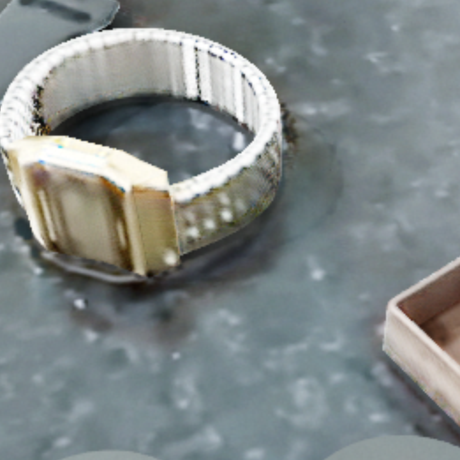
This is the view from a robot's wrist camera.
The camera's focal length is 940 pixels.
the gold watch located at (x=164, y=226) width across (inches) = 2.3
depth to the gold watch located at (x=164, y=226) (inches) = 7.2
